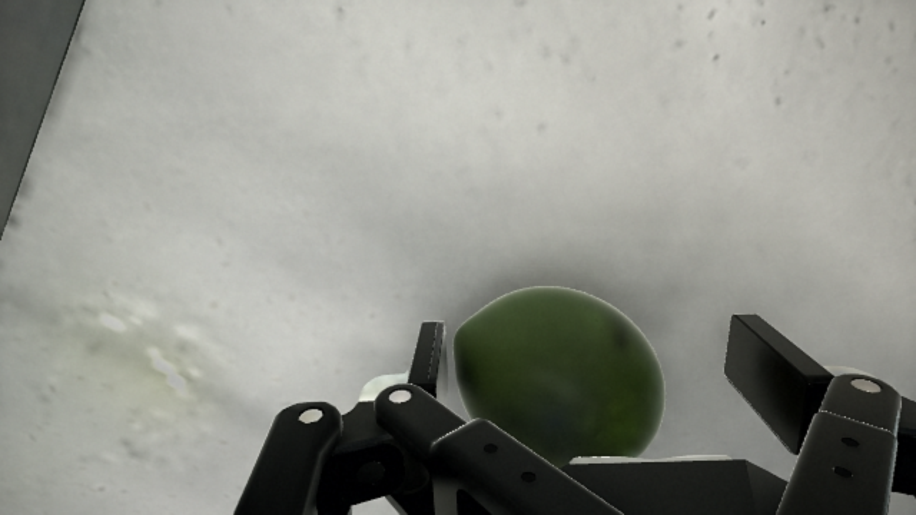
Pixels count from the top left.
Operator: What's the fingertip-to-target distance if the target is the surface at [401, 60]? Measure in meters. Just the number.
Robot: 0.100
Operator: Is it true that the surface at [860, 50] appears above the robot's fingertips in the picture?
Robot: yes
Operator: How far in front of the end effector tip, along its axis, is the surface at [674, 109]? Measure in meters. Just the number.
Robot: 0.011
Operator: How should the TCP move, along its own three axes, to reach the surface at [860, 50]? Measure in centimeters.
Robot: 7.7 to the right, 8.5 up, 1.0 forward
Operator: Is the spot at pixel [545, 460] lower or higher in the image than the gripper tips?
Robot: lower
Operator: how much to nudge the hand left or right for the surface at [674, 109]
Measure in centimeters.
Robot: 2.6 to the right
